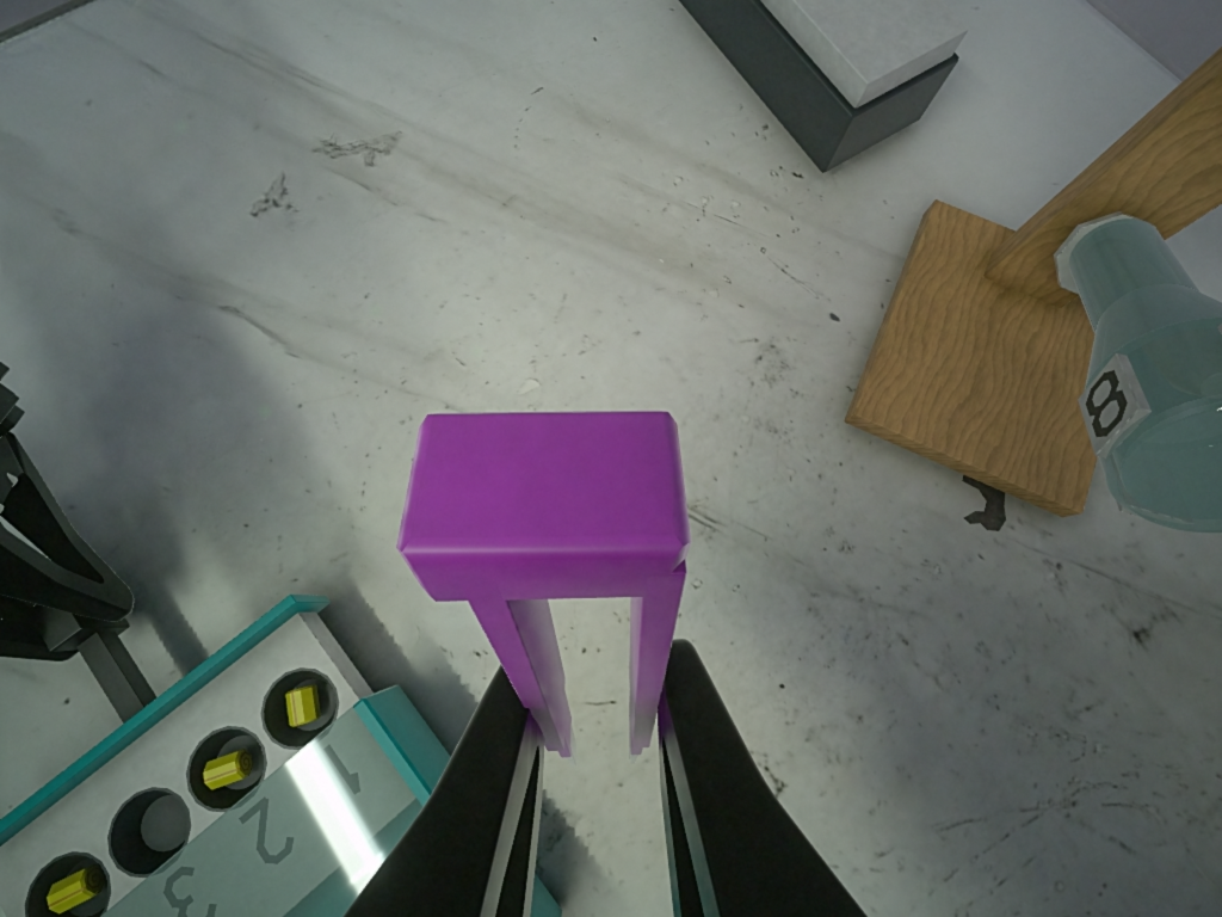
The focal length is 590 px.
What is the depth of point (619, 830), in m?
0.242
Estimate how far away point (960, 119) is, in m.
0.333
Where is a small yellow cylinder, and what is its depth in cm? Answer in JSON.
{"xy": [223, 771], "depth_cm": 21.7}
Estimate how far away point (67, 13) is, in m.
0.348
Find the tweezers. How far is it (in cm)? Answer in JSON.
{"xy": [489, 491], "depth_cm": 4.4}
